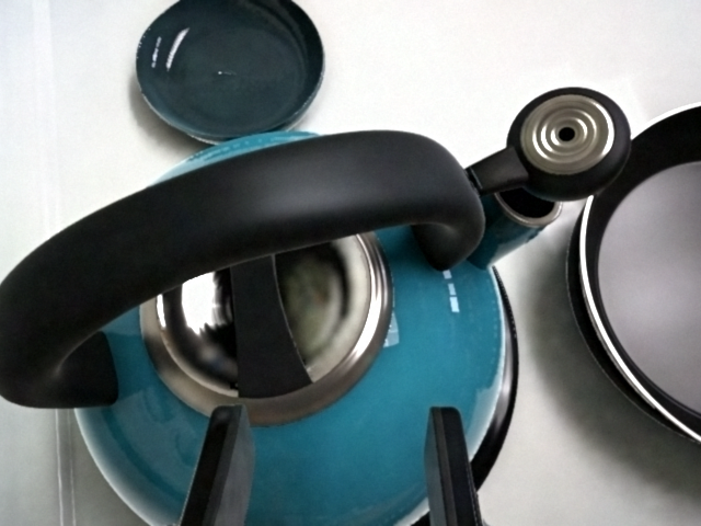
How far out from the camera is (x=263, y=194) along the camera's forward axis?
117 mm

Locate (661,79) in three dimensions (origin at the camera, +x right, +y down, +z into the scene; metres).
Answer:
(0.216, -0.128, 0.358)

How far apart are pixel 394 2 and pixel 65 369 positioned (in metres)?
0.34

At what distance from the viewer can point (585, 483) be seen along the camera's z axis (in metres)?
0.28

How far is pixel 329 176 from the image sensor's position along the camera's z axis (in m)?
0.12

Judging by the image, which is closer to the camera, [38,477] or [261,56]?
[38,477]

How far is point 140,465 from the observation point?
0.630 feet

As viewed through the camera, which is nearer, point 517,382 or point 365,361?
point 365,361

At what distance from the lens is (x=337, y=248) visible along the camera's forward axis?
201mm

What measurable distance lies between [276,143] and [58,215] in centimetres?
19.8

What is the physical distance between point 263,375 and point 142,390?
50mm

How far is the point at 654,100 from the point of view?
13.90 inches

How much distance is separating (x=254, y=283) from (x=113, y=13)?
1.108 ft

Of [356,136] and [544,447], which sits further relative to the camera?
[544,447]

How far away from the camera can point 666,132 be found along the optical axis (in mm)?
305

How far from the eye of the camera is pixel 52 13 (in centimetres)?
40.4

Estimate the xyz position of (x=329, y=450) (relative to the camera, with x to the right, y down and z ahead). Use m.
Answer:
(-0.007, 0.065, 0.181)
